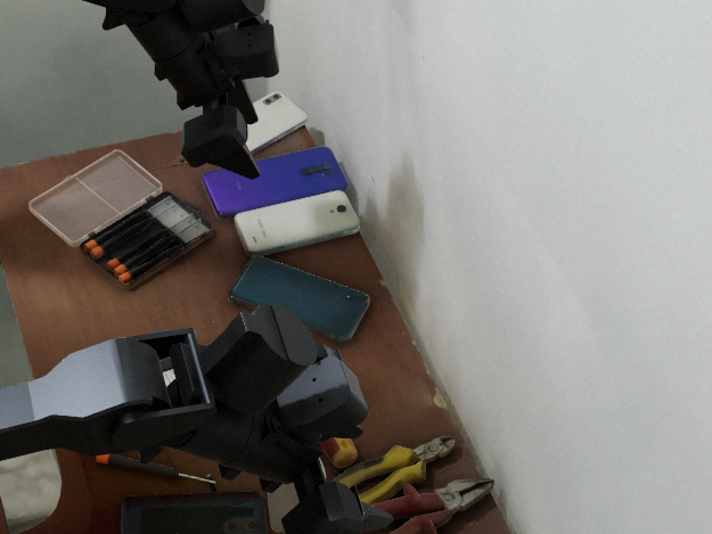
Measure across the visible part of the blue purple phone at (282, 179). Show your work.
True size ≈ 16.1 cm
Edges: (208, 198), (339, 165)
Apparent size = sqrt((339 - 208)^2 + (198 - 165)^2) = 135 px
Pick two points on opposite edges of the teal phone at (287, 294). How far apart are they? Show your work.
True size ≈ 14.4 cm
Edges: (238, 276), (359, 321)
Apparent size = sqrt((359 - 238)^2 + (321 - 276)^2) = 129 px
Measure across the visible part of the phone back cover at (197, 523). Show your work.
True size ≈ 14.2 cm
Edges: (120, 526), (267, 521)
Apparent size = sqrt((267 - 120)^2 + (526 - 521)^2) = 147 px
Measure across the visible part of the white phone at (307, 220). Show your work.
True size ≈ 13.6 cm
Edges: (239, 237), (353, 210)
Apparent size = sqrt((353 - 239)^2 + (237 - 210)^2) = 117 px
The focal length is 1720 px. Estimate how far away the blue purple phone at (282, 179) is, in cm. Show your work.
Depth = focal length * true size / apparent size = 1720 * 16.1 / 135 = 205.1 cm
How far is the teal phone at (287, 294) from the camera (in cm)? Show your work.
Depth = focal length * true size / apparent size = 1720 * 14.4 / 129 = 192.0 cm
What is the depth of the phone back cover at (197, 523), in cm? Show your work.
Depth = focal length * true size / apparent size = 1720 * 14.2 / 147 = 166.1 cm
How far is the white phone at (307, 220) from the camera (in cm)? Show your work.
Depth = focal length * true size / apparent size = 1720 * 13.6 / 117 = 199.9 cm
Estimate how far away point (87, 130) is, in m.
2.26
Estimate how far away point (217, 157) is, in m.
1.65
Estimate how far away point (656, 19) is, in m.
1.20
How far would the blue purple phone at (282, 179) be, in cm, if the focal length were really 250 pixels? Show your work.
Depth = focal length * true size / apparent size = 250 * 16.1 / 135 = 29.8 cm
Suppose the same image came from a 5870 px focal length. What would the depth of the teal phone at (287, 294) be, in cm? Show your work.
Depth = focal length * true size / apparent size = 5870 * 14.4 / 129 = 655.3 cm
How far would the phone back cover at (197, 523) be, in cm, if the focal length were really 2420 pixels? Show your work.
Depth = focal length * true size / apparent size = 2420 * 14.2 / 147 = 233.8 cm
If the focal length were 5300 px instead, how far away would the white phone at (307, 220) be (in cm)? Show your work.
Depth = focal length * true size / apparent size = 5300 * 13.6 / 117 = 616.1 cm
